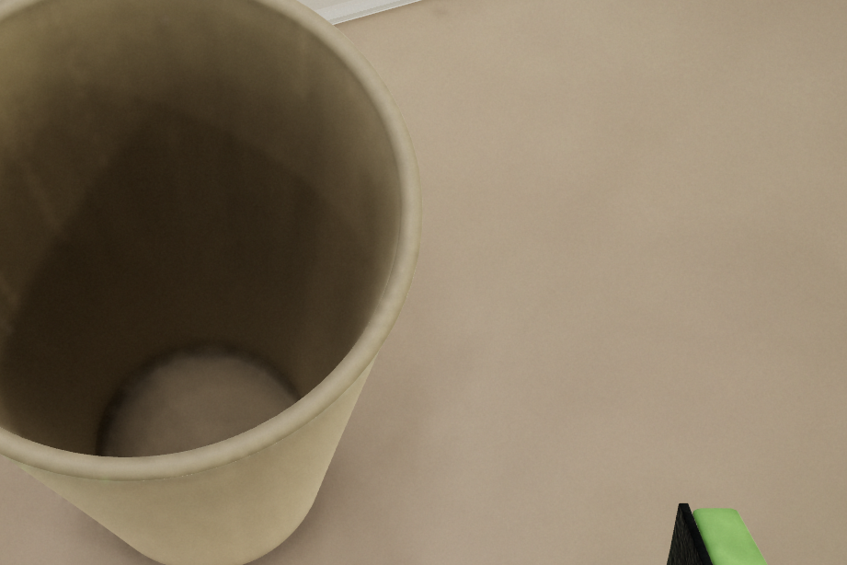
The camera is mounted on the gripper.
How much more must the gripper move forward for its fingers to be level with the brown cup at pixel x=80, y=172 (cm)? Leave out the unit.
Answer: 10.5
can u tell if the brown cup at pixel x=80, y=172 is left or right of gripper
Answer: left
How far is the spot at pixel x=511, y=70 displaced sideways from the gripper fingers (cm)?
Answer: right by 7.1
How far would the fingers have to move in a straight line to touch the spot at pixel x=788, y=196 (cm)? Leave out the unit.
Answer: 26.3
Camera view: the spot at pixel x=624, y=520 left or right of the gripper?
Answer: right
